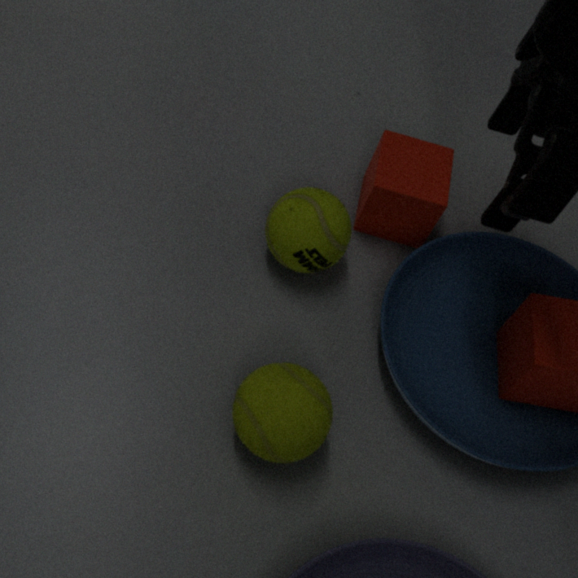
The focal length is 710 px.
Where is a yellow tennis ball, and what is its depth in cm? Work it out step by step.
Position in the image: (274, 419)
Edge pixels: (278, 463), (286, 362)
Span in the image = √((286 − 278)² + (463 − 362)²) = 101 px
Physical span ≈ 6.7 cm
Distance = focal length × physical span ÷ span in the image = 710 × 6.7 ÷ 101 = 47.1 cm
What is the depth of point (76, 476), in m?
0.480
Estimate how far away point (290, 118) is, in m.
0.659
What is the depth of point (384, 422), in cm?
52.7
